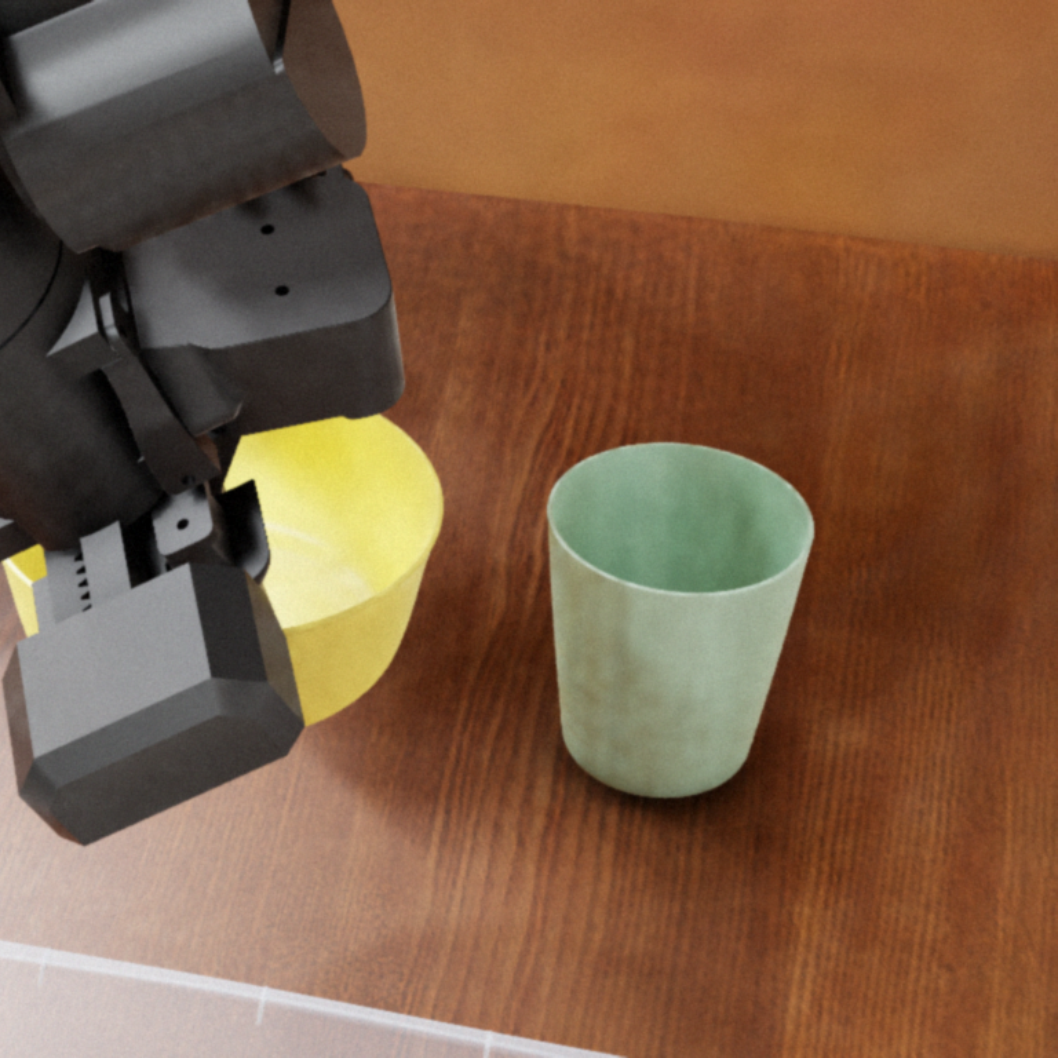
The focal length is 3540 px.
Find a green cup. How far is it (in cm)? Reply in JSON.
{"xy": [670, 544], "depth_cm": 105.5}
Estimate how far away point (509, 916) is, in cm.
99.5
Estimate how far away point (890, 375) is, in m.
1.234
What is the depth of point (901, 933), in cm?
99.5
